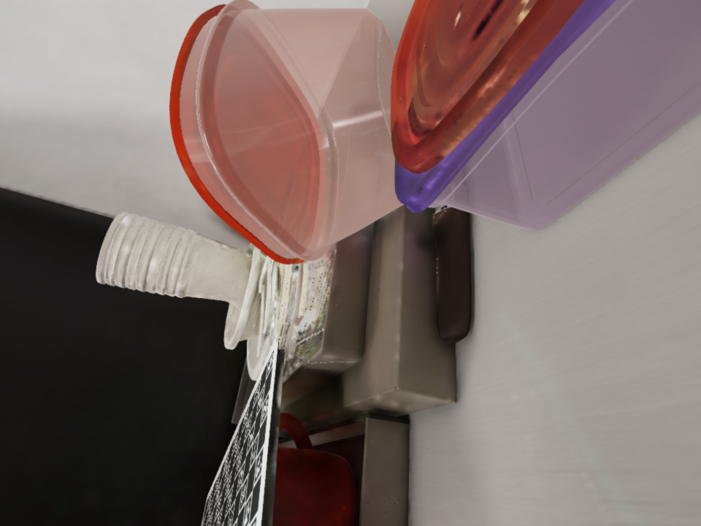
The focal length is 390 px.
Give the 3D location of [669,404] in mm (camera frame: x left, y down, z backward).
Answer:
(-110, 49, -125)

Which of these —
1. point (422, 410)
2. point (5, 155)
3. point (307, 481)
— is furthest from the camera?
point (5, 155)

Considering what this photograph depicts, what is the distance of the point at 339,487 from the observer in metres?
0.315

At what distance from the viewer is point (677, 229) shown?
13.6cm

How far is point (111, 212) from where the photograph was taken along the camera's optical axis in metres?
0.653

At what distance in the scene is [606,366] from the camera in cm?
15.0

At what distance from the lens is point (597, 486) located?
0.462 feet

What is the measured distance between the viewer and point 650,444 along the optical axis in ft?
0.417

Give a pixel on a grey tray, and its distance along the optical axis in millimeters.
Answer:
[339,336], 282 millimeters

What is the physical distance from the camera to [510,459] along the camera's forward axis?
18.4 cm

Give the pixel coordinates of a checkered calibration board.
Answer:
(255, 460)

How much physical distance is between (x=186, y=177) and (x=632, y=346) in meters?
0.552

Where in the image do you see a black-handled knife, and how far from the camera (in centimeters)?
(456,258), 26.0 centimeters

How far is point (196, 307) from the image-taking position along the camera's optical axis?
63.3 cm

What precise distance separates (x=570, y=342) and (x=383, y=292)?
0.135 meters

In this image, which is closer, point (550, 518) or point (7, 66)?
point (550, 518)

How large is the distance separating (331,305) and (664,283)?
203mm

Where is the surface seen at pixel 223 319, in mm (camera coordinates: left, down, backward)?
(194, 88, -638)

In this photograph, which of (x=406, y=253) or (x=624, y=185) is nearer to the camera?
(x=624, y=185)

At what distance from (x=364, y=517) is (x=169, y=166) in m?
0.481
